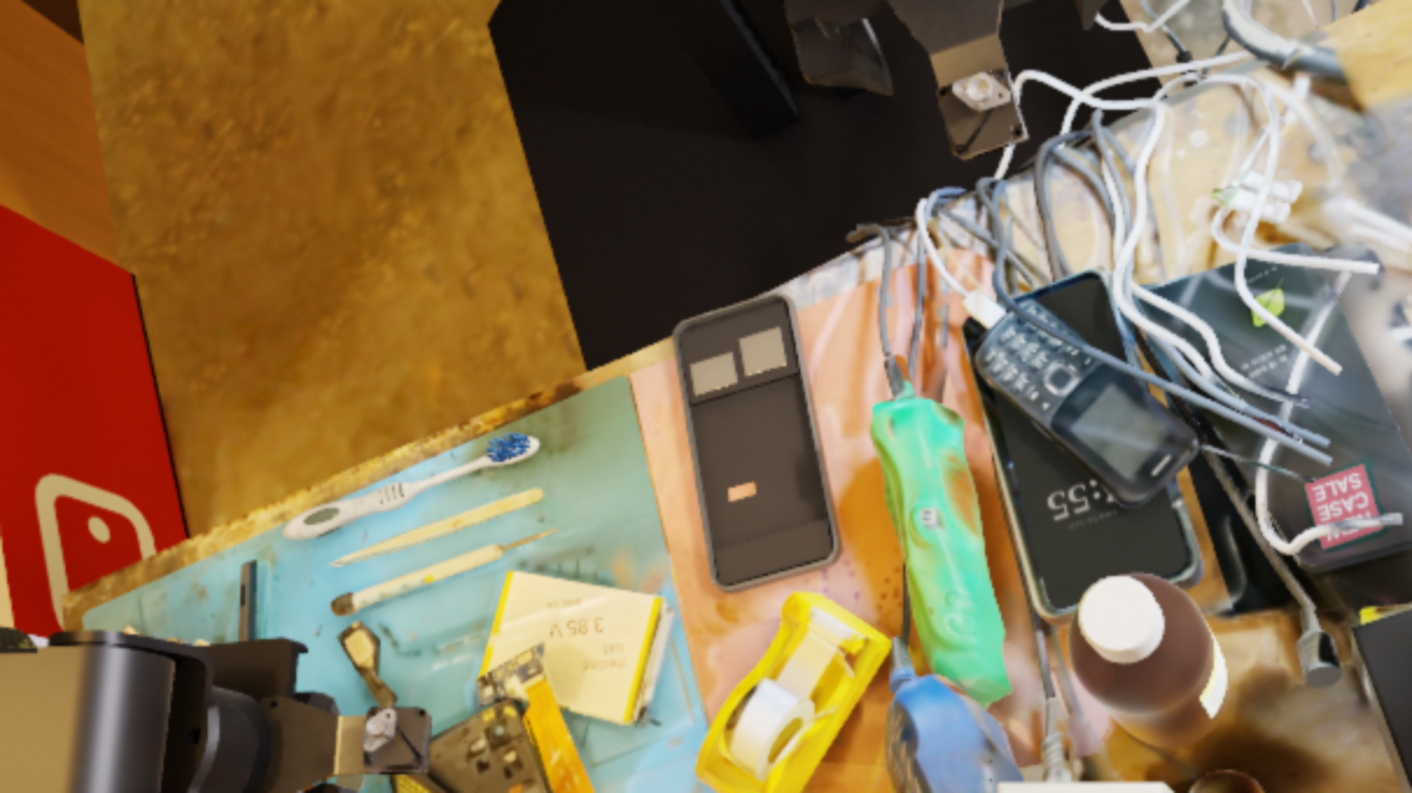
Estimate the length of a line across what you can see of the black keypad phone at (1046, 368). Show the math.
Real size ≈ 13.7 cm
Opposite edges: (967, 298), (1171, 479)
Size in pixels = √((1171 - 967)² + (479 - 298)²) = 273 px
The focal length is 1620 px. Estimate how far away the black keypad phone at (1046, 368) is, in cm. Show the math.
Distance from the camera = focal length · real size / size in pixels = 1620 · 13.7 / 273 = 81.3 cm
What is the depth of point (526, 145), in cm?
167.3
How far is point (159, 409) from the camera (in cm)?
200.6
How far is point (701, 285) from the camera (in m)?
1.559
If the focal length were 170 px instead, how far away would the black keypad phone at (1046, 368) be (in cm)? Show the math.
Distance from the camera = focal length · real size / size in pixels = 170 · 13.7 / 273 = 8.5 cm
